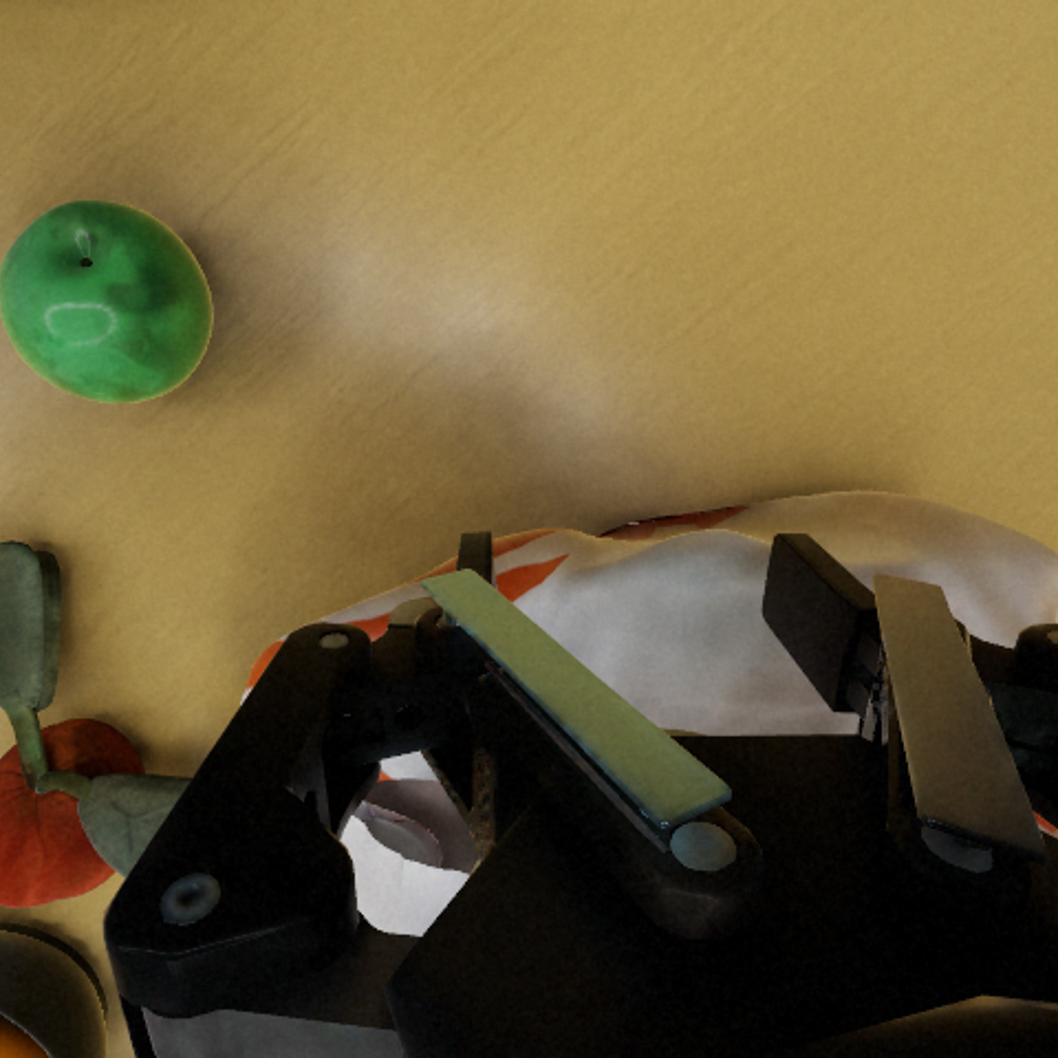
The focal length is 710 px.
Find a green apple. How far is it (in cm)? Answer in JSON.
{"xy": [133, 289], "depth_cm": 27.6}
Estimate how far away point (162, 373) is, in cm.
30.2
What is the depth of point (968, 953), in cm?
6.5
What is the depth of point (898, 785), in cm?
7.6
